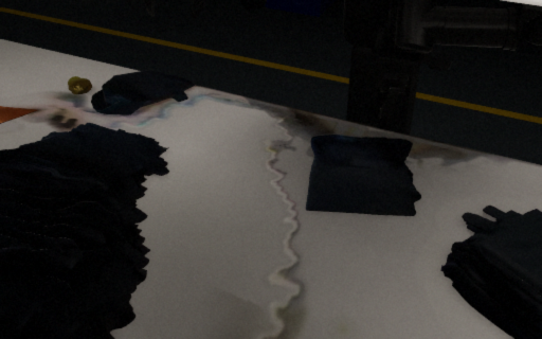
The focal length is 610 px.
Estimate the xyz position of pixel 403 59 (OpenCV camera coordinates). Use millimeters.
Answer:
(292, -241, 1345)

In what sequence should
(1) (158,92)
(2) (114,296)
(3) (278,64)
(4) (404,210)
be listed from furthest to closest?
(3) (278,64), (1) (158,92), (4) (404,210), (2) (114,296)

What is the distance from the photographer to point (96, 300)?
1.070 meters

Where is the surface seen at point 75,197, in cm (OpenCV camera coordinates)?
(-40.4, 5.8, 126.3)

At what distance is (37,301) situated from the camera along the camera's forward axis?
3.362ft

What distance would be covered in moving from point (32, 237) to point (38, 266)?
74 millimetres

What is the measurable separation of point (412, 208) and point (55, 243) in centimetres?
71.7

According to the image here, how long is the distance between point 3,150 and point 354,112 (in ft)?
3.121

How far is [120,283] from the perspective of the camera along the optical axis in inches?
44.34

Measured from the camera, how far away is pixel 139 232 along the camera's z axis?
49.05 inches

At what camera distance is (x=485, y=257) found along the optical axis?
1120 millimetres

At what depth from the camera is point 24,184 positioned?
1294 mm

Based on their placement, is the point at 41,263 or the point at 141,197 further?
the point at 141,197

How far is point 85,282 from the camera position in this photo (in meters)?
1.094

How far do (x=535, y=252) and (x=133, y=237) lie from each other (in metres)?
0.785

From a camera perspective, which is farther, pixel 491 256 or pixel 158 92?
pixel 158 92

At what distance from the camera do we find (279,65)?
339.5 centimetres

